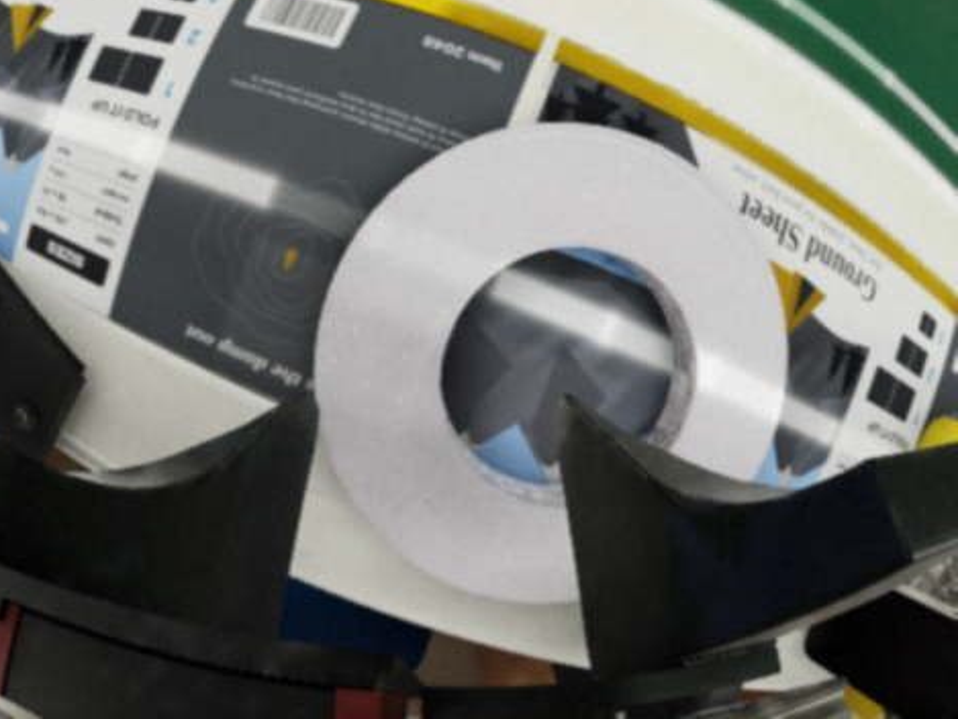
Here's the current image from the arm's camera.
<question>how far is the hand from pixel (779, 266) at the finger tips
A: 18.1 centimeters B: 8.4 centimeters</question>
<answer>A: 18.1 centimeters</answer>
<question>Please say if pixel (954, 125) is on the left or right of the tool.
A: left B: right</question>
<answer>B: right</answer>
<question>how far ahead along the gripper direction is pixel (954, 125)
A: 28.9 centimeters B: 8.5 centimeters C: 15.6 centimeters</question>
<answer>C: 15.6 centimeters</answer>
